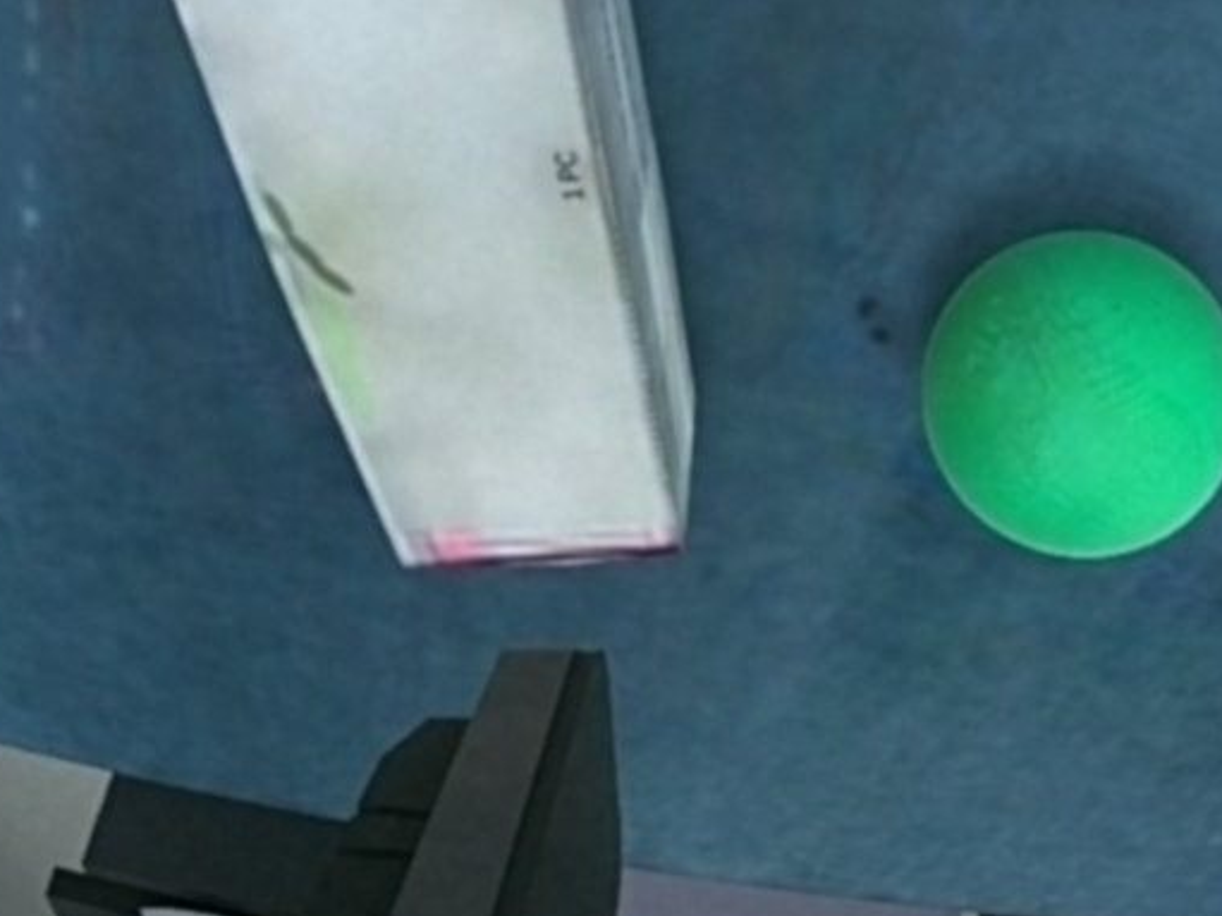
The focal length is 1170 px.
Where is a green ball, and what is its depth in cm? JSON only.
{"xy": [1067, 448], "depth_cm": 19.0}
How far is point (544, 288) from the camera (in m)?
0.183
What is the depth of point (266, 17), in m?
0.145
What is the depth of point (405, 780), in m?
0.070
